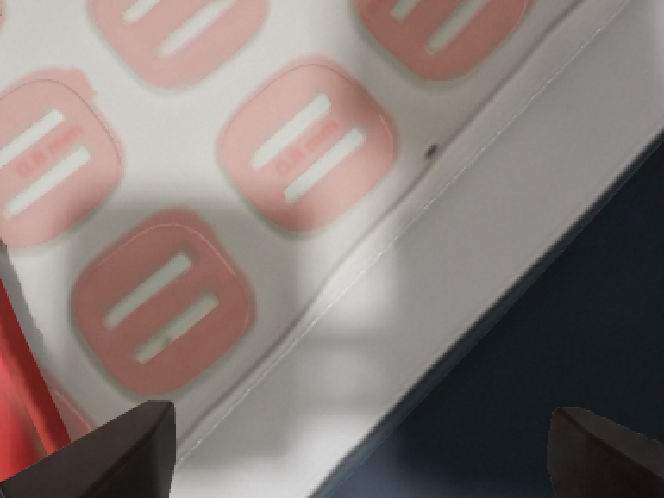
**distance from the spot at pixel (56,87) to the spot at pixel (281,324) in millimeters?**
Straight line: 86 mm.

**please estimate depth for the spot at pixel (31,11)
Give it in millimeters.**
The spot at pixel (31,11) sits about 187 mm away.

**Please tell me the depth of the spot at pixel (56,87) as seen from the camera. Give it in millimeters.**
Approximately 185 mm.

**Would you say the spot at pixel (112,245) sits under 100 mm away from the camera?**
no

